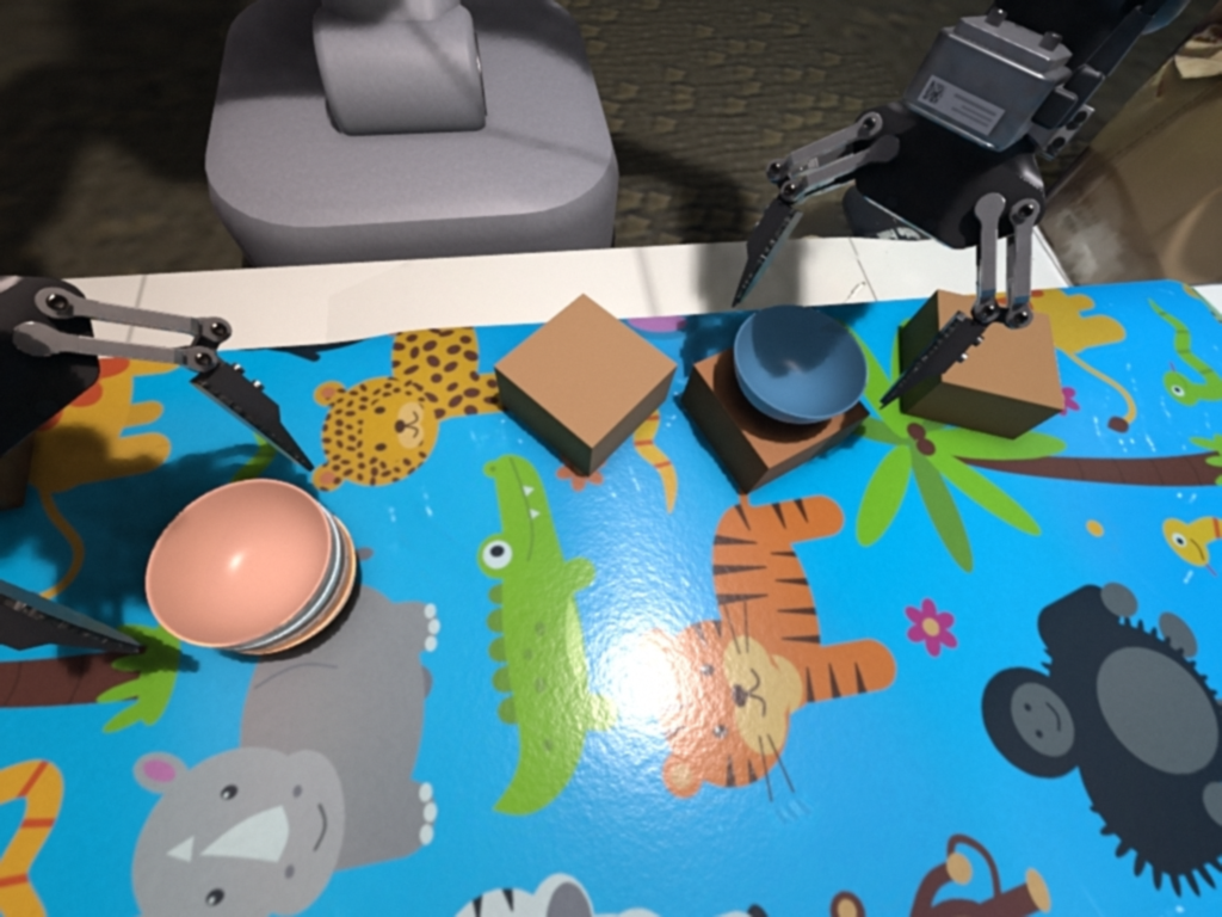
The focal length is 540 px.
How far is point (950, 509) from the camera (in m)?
0.365
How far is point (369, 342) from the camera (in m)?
0.387
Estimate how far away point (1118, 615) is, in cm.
34.3
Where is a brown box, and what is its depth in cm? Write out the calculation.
Location: (582, 381)
Edges: (531, 334), (639, 426)
Apparent size = √((639 - 531)² + (426 - 334)²) = 142 px
True size ≈ 9.2 cm
Depth = focal length · true size / apparent size = 540 · 9.2 / 142 = 35.0 cm
